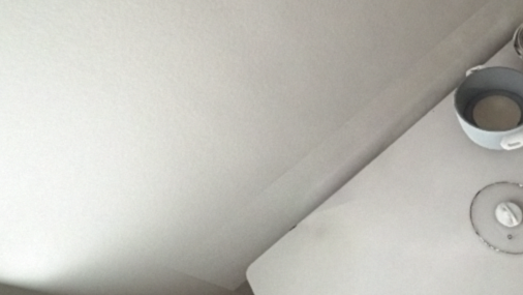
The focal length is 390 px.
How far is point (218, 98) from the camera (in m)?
0.832
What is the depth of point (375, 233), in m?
1.160
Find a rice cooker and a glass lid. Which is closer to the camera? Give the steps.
Rice cooker: pixel (513, 96), depth ≈ 115.4 cm
Glass lid: pixel (501, 226), depth ≈ 102.7 cm
Compare the depths: 102.7 < 115.4
Answer: glass lid
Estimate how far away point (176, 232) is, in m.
0.993
